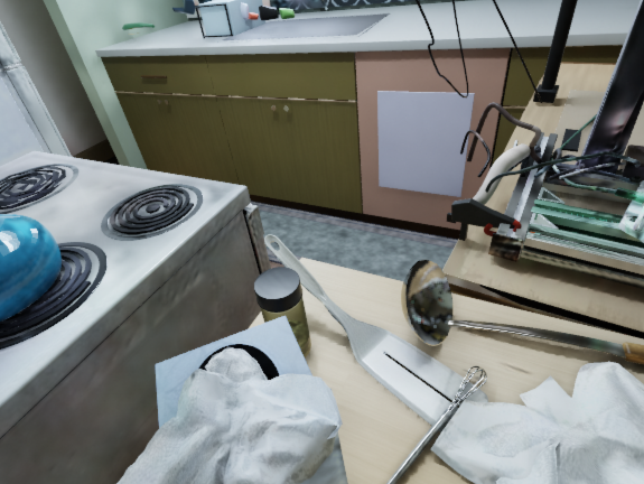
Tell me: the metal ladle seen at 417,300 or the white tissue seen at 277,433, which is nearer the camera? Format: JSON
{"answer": "white tissue"}
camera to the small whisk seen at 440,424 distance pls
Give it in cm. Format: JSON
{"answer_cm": 36.9}
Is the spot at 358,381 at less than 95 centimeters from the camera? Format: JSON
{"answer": true}
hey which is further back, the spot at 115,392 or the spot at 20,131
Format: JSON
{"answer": "spot at 20,131"}
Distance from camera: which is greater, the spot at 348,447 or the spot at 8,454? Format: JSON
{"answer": "spot at 8,454"}
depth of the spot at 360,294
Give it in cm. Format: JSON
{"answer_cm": 52.5}
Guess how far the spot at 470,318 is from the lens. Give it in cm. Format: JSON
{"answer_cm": 47.5}
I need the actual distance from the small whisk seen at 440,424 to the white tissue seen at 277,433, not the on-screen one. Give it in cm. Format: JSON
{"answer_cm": 19.6}
